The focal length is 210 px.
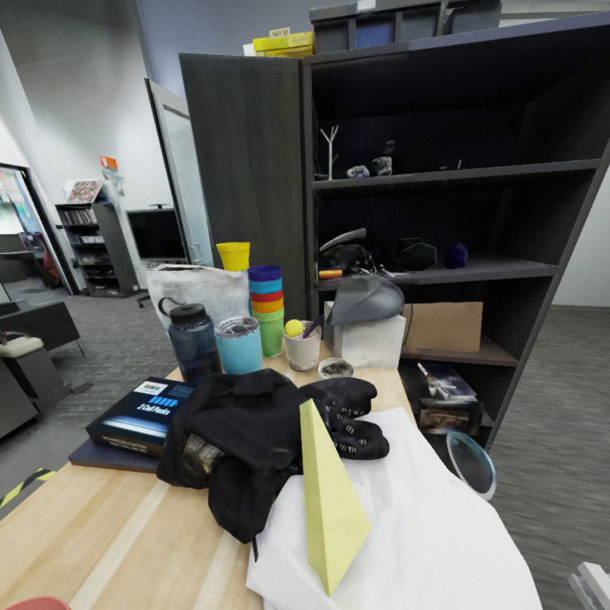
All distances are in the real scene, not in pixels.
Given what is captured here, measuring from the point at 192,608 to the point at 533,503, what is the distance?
1.71 meters

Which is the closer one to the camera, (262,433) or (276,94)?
(262,433)

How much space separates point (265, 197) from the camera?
828mm

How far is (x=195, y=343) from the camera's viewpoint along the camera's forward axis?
421 millimetres

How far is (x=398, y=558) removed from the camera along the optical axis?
228 millimetres

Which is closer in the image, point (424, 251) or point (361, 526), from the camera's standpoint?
point (361, 526)

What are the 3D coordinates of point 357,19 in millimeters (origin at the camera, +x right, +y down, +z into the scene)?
(171, -937, 686)

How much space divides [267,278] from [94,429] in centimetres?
40.8

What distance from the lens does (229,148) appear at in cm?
75.9

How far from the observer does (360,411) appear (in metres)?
0.37

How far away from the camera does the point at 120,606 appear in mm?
217

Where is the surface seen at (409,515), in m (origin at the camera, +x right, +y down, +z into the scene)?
(0.130, 0.263, 0.261)

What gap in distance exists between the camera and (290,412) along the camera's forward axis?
0.34 meters

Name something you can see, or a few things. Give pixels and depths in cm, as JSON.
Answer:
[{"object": "yellow wedge", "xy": [326, 482], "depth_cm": 24.4}, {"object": "flat dark slab", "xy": [99, 453], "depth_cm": 34.6}]

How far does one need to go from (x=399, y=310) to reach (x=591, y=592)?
16.33 inches

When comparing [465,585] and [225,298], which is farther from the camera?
[225,298]

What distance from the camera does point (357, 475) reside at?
0.30 meters

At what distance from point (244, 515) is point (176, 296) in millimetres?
417
